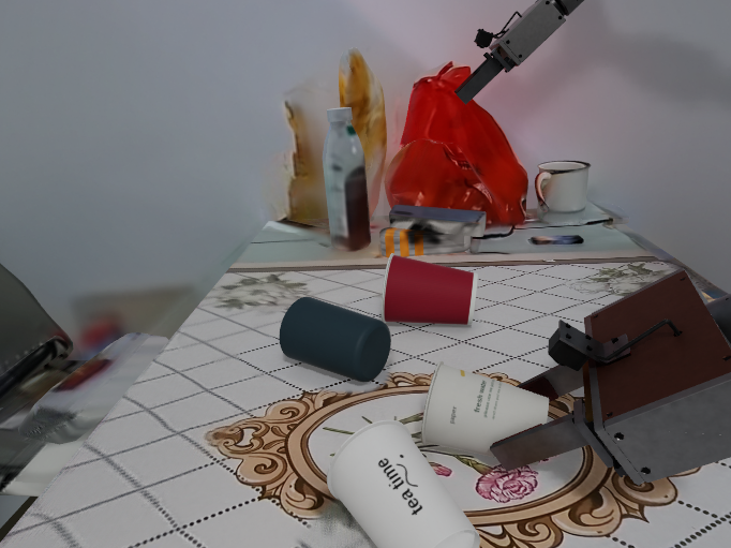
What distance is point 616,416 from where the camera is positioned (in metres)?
0.302

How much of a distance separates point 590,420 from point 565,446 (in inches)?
1.61

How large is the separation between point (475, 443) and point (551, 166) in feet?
2.424

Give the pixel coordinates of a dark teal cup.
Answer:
[307, 329]

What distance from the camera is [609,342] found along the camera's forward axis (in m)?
0.370

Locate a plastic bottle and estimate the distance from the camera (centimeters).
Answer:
[349, 159], 85.3 centimeters

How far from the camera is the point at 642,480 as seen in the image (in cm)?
30.5

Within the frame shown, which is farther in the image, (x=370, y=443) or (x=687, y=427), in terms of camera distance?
(x=370, y=443)

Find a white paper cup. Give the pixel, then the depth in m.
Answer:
(403, 502), 0.311 m

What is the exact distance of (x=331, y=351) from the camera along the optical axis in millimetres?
508

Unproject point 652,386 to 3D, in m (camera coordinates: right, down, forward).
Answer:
(0.168, 0.066, 0.303)

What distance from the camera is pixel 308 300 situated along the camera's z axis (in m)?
0.556

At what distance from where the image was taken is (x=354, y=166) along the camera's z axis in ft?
2.822

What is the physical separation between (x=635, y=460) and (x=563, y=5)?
2.279 feet

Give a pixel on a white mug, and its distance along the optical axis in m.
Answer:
[557,200], 0.937 m

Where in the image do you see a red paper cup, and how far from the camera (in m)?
(449,299), 0.592 m

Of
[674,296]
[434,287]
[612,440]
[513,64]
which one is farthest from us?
[513,64]

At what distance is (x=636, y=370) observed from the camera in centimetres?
32.6

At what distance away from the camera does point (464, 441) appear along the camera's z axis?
39.6cm

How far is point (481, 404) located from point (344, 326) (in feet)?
0.553

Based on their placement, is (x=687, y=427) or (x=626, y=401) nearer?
(x=687, y=427)

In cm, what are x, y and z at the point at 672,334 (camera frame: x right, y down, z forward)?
(19.8, 3.8, 33.3)
